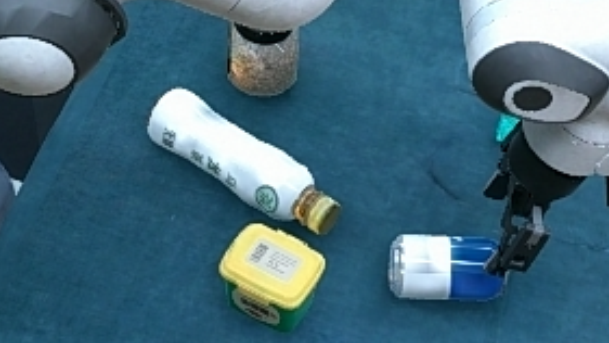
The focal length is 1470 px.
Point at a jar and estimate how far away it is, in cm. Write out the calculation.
Pixel: (271, 74)
Opposite edges: (227, 57), (299, 57)
Size in the image = 299 - 227 = 72 px
Actual size ≈ 7.6 cm
Depth = focal length * actual size / size in the image = 1470 * 7.6 / 72 = 155.2 cm
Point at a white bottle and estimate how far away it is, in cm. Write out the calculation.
Pixel: (256, 172)
Opposite edges: (154, 105), (312, 208)
Size in the image = sqrt((312 - 154)^2 + (208 - 105)^2) = 189 px
Actual size ≈ 20.1 cm
Depth = focal length * actual size / size in the image = 1470 * 20.1 / 189 = 156.3 cm
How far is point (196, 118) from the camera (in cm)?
152.2
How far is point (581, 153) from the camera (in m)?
1.263
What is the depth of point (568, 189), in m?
1.325
